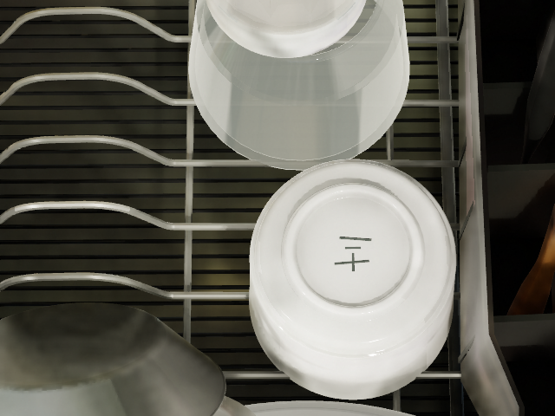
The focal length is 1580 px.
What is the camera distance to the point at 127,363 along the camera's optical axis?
59.0 centimetres

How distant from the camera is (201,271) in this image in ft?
2.413

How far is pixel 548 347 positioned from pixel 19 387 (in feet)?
0.682

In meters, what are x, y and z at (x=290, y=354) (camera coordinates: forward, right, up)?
(0.615, 0.005, -0.057)

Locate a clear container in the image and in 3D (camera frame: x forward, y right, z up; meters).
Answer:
(256, 84), at (0.623, -0.008, 0.049)

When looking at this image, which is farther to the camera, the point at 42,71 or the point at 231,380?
the point at 42,71

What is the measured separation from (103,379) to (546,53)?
199mm

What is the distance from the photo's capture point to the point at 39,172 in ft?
2.466

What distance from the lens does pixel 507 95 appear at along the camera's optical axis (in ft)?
1.979

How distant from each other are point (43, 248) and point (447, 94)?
20.4 cm

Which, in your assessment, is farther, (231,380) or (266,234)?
(231,380)

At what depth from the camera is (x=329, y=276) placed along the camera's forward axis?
587mm

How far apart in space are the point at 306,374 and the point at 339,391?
1.8 centimetres

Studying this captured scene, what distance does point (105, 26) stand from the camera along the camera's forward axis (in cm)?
77.5

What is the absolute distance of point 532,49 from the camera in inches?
27.54

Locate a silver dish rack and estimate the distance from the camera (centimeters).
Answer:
(162, 33), 69.4 centimeters

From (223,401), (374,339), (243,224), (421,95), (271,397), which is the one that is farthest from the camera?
(421,95)

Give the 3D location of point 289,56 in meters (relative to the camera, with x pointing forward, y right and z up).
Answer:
(0.602, 0.004, 0.058)

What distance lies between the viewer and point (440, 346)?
2.144ft

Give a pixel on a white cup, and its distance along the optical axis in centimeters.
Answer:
(332,264), 58.8 centimeters
